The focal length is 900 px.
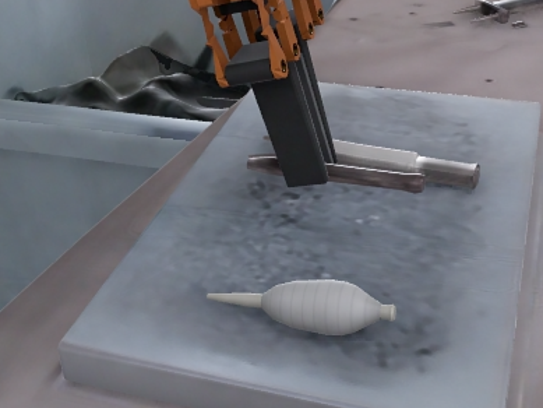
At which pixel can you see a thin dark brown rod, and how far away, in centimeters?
(338, 171), 45.1 centimeters

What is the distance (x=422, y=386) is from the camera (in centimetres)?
38.4

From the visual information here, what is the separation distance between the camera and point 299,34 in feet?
1.409

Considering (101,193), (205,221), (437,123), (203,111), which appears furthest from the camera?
(203,111)

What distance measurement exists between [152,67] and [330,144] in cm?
137.1

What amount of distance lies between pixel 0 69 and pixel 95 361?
1251 mm

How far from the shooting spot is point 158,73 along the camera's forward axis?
70.42 inches

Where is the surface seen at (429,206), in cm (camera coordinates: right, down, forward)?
(8.8, 0.1, 50.0)

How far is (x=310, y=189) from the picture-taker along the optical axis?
0.519 m

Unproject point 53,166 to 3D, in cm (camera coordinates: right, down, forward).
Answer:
(-23.0, -3.9, 93.9)

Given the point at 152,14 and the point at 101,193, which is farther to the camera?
the point at 152,14

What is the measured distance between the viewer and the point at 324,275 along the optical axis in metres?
0.450

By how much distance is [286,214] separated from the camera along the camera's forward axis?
49.8 cm

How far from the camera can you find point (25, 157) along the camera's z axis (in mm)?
941

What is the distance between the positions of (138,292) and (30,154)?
0.536 m

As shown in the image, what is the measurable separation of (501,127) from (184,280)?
0.792 ft

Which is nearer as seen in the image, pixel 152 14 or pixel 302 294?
pixel 302 294

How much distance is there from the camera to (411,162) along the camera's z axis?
514mm
